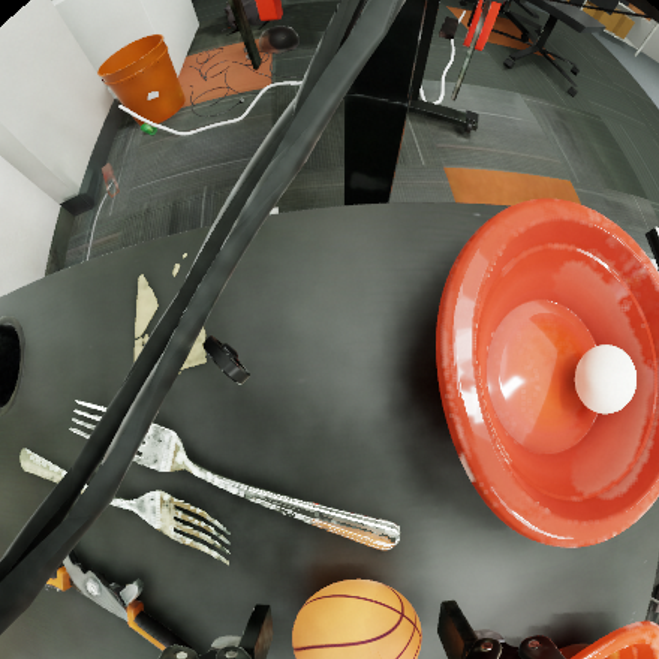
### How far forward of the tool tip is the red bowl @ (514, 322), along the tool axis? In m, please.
0.019 m

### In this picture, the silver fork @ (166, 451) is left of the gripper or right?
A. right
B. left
B

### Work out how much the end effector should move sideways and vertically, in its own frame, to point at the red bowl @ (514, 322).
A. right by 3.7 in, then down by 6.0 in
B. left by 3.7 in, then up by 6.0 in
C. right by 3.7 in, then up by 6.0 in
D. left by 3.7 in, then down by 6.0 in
C

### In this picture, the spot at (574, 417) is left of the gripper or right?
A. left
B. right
B

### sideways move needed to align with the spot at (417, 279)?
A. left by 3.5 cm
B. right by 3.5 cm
B

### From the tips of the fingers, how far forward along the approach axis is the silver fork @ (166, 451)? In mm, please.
15 mm

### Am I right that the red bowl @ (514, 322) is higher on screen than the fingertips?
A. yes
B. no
A

